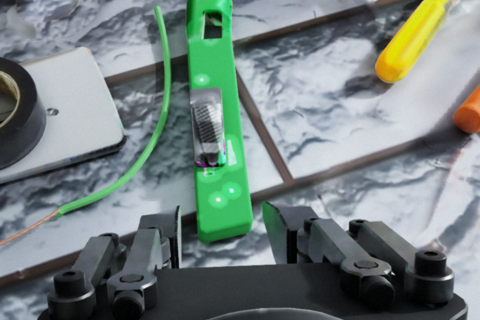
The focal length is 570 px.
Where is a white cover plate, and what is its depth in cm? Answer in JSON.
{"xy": [94, 113], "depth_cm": 28.1}
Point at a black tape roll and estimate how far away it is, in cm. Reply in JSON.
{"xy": [23, 120], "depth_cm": 25.8}
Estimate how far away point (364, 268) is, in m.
0.125
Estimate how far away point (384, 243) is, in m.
0.140
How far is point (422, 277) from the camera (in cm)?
11.9
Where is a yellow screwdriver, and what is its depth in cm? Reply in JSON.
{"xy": [412, 31], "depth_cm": 29.0}
